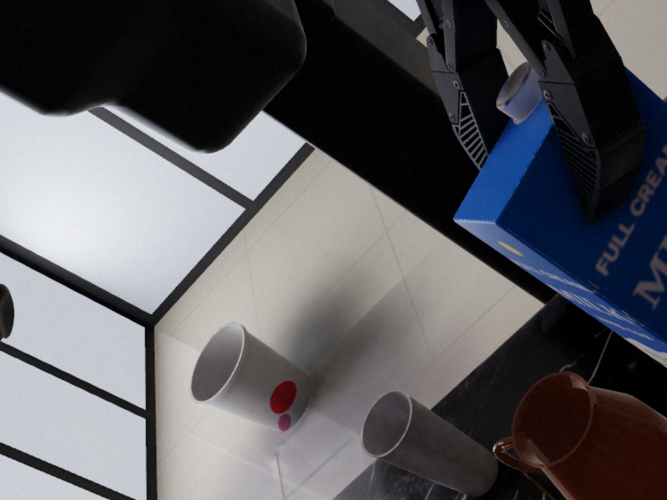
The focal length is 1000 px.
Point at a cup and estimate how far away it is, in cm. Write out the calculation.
Location: (413, 432)
Edges: (365, 415), (497, 467)
Apparent size = √((497 - 365)² + (467 - 415)²) = 142 px
True size ≈ 13.7 cm
Distance from the camera = focal length × true size / apparent size = 1000 × 13.7 / 142 = 96.5 cm
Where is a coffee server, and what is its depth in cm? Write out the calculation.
Location: (637, 474)
Edges: (566, 499), (628, 394)
Apparent size = √((628 - 566)² + (499 - 394)²) = 122 px
True size ≈ 9.8 cm
Distance from the camera = focal length × true size / apparent size = 1000 × 9.8 / 122 = 80.3 cm
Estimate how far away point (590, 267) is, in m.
0.464
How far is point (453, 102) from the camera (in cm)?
50.4
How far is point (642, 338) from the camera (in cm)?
52.5
